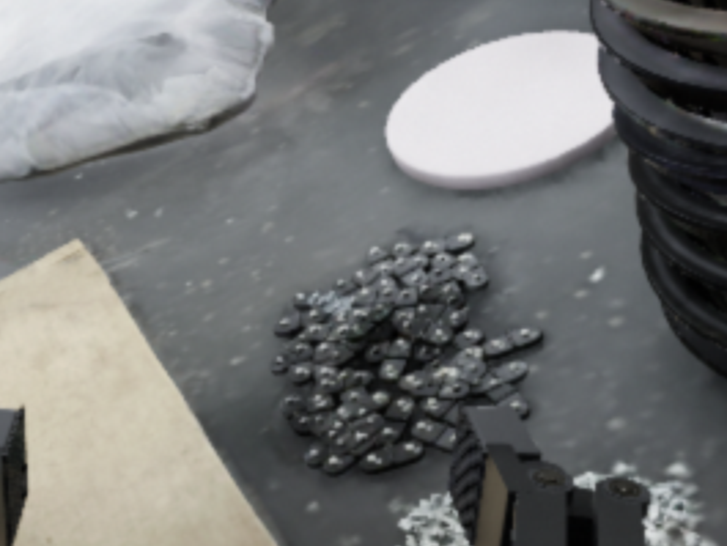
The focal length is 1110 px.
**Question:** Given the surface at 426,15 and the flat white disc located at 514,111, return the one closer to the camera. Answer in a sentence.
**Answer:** That would be the flat white disc located at 514,111.

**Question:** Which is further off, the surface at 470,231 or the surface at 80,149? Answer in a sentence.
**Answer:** It would be the surface at 80,149.

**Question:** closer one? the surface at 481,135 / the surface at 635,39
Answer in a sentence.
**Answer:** The surface at 635,39 is the nearer one.

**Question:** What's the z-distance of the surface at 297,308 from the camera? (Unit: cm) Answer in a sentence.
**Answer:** I'd estimate 48.4 centimetres.

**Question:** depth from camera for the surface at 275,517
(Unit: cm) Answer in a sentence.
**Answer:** It's about 39.6 centimetres away.

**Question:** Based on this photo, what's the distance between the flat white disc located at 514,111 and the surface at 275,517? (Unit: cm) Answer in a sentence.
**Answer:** The distance is about 23.6 centimetres.

